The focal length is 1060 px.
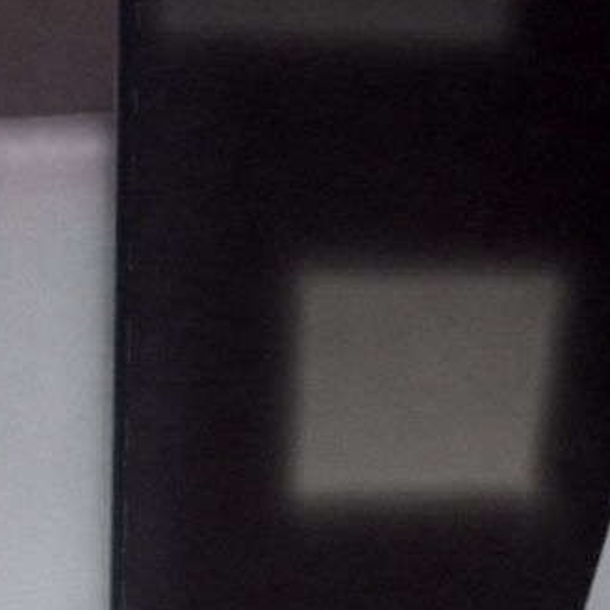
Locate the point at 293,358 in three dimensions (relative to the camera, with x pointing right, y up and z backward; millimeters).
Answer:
(-1, -7, -136)

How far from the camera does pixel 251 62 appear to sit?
116 mm

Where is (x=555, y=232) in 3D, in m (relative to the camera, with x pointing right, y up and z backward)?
(0.031, 0.009, -0.129)

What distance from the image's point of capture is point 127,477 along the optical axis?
5.68 inches

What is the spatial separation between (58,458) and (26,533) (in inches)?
0.59

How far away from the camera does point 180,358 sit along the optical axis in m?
0.14

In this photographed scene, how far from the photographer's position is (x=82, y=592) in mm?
168

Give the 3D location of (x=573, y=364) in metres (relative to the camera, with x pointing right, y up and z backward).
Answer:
(0.036, -0.008, -0.140)

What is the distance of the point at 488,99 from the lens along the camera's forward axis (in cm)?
12.0

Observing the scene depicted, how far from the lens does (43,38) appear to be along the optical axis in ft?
0.53

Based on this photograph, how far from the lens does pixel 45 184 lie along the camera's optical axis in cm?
13.3

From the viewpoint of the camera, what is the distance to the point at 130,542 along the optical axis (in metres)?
0.15

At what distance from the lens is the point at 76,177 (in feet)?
0.43
